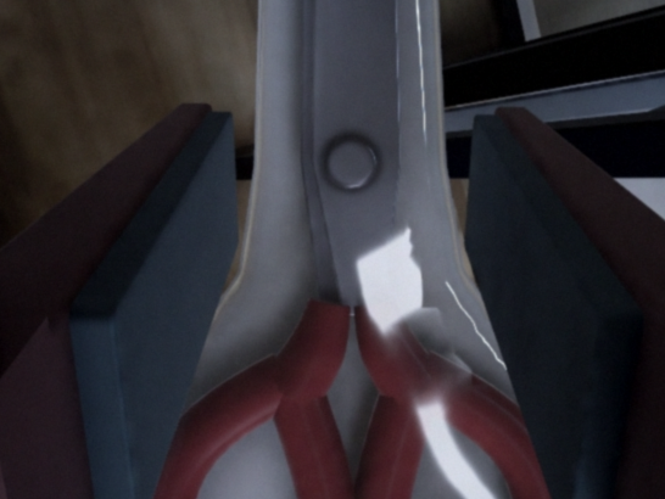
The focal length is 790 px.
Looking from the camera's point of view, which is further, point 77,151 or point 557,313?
point 77,151

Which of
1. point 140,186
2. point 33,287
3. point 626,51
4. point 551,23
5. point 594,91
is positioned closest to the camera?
point 33,287

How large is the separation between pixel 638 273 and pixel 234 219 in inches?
2.52

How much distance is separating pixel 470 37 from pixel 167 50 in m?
0.32

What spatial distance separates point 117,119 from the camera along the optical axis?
0.68 m

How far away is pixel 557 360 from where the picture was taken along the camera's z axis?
6.3 cm

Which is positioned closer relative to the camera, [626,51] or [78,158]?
[626,51]

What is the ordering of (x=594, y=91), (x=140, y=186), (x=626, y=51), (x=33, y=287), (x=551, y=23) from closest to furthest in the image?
(x=33, y=287) < (x=140, y=186) < (x=626, y=51) < (x=594, y=91) < (x=551, y=23)

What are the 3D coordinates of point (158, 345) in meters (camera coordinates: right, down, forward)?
(-0.014, 0.008, 0.066)

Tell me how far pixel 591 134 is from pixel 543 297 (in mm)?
247

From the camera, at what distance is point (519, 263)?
3.03 inches

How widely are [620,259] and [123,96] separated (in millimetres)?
671

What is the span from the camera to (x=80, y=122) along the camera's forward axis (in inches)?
26.47

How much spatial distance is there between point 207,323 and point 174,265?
19 mm

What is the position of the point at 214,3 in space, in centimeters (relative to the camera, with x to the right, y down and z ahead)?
(-10.5, -22.0, 71.3)

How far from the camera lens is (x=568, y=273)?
60 mm

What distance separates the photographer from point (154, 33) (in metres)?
0.69

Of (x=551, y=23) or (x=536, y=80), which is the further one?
(x=551, y=23)

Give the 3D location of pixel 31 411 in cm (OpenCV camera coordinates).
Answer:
(-1.8, 1.0, 4.7)

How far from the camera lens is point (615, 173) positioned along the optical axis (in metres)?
0.29

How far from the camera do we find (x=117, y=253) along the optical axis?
6.2 cm

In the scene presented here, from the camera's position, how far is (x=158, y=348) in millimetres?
66

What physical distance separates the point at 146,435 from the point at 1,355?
0.02m
